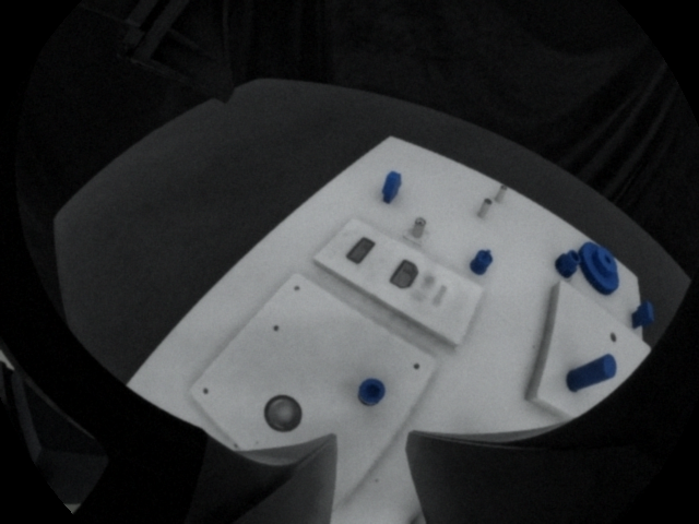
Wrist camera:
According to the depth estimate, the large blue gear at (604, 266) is 0.165 m from the camera.
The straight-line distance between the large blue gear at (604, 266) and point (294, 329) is 0.287 m.
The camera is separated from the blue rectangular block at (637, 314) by 0.143 m.
